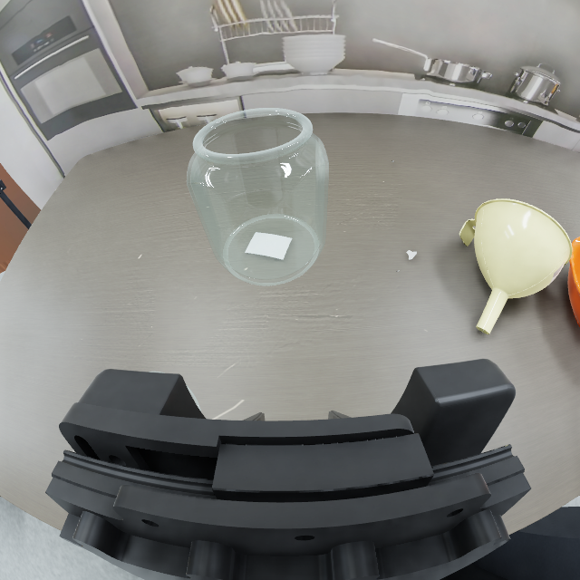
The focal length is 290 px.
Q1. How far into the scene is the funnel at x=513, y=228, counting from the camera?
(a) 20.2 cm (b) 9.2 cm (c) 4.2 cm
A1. a

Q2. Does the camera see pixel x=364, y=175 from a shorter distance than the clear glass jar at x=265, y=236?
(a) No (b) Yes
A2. a

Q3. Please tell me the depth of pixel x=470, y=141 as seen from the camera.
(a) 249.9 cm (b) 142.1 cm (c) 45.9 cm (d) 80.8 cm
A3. c

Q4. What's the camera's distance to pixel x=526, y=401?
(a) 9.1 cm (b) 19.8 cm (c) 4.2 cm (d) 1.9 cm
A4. b

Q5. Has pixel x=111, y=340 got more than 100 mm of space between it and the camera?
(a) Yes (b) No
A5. a

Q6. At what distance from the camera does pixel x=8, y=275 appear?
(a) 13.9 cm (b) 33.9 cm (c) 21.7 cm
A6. b

